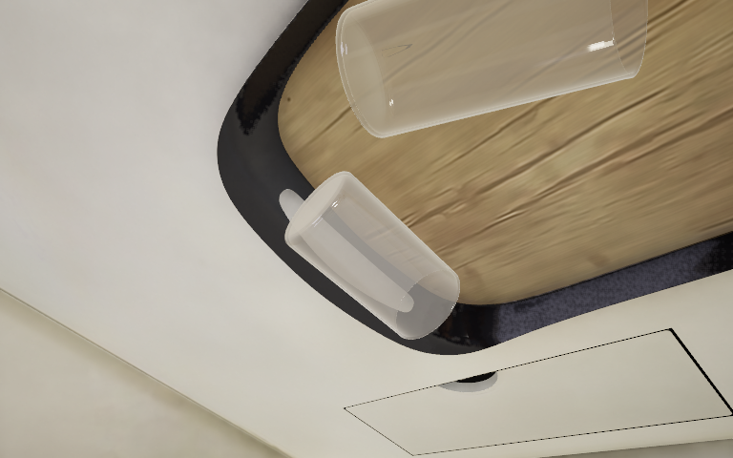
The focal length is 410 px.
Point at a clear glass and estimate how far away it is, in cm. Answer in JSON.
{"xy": [397, 276], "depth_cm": 27.2}
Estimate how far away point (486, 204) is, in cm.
28.7
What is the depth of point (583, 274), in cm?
30.8
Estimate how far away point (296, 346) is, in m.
0.486
